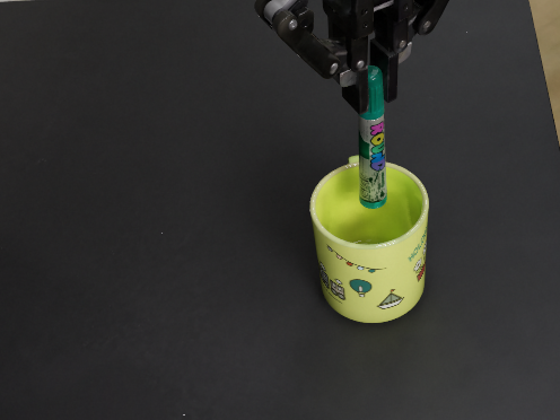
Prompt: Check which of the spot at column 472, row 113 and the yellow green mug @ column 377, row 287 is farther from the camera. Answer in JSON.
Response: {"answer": "spot at column 472, row 113"}

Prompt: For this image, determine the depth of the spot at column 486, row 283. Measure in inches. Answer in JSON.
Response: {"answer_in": 25.1}

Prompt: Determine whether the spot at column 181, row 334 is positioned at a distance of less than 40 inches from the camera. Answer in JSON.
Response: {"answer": true}

